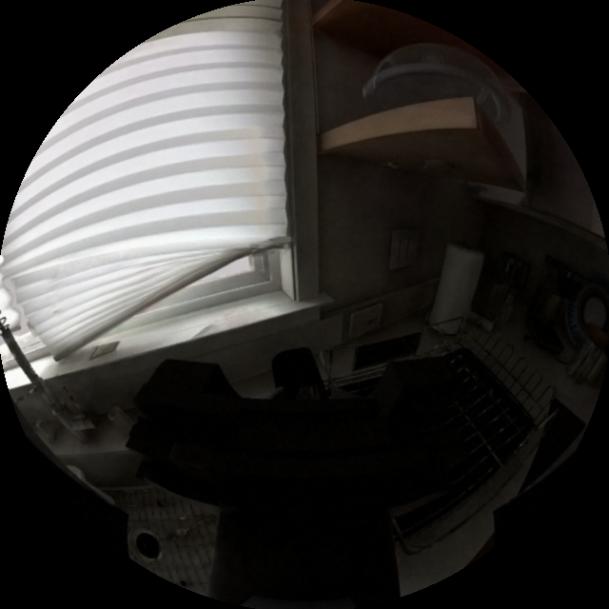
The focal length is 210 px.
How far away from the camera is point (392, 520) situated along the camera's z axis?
4.40 inches

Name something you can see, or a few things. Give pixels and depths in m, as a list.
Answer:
- paper towel roll (461, 290): 0.521 m
- black dish rack (493, 442): 0.227 m
- tap fixture (93, 418): 0.261 m

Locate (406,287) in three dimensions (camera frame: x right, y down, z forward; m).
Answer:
(0.360, -0.059, 0.687)

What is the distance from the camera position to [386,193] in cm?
47.8

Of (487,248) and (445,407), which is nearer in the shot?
(445,407)

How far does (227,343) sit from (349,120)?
575mm

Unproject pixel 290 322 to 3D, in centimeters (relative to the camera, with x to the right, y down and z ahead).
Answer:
(-3.2, 4.1, 48.9)

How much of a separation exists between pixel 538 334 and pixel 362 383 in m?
0.82

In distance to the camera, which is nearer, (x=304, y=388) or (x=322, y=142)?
(x=304, y=388)

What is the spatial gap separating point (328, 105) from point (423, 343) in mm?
683

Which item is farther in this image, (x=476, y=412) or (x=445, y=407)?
(x=476, y=412)

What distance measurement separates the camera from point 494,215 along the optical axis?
2.622 ft

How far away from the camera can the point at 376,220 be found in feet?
1.64

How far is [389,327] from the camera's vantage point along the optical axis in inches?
25.87

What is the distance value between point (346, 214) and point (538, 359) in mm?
850

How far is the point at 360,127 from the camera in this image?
0.23 meters

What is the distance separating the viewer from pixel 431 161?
0.29m

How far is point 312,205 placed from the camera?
387mm
